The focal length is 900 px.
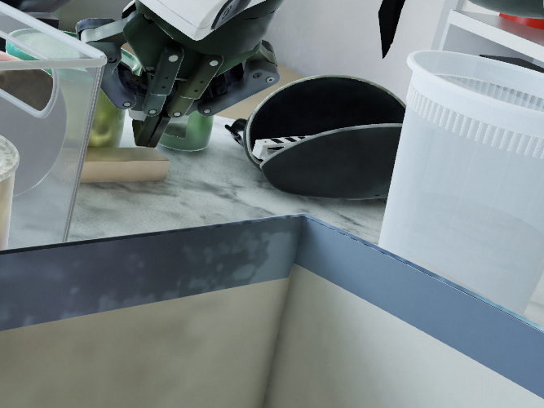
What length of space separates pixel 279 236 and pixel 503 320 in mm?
77

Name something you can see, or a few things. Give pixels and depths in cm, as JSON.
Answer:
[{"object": "translucent bucket", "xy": [486, 184], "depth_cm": 44.0}]

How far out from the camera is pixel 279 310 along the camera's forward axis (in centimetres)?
30.3

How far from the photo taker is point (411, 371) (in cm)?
27.0

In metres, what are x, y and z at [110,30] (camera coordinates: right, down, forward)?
(-0.092, -0.099, 0.517)

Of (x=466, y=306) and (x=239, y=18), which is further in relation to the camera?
(x=239, y=18)

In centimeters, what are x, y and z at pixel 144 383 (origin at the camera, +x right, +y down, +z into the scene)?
(-3.9, 5.6, 27.6)

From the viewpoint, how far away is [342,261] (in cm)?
28.4

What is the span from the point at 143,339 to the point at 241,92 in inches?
12.63

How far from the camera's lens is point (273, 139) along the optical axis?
2.166 feet

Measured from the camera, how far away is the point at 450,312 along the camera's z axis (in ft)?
0.85

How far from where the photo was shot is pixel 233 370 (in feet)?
0.99

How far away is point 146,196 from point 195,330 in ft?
1.02

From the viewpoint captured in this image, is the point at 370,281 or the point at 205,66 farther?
the point at 205,66

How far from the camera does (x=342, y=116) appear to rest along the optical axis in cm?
73.8

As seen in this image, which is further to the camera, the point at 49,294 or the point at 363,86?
the point at 363,86

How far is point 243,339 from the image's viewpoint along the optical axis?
0.976 feet

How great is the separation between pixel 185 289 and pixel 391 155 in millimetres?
388
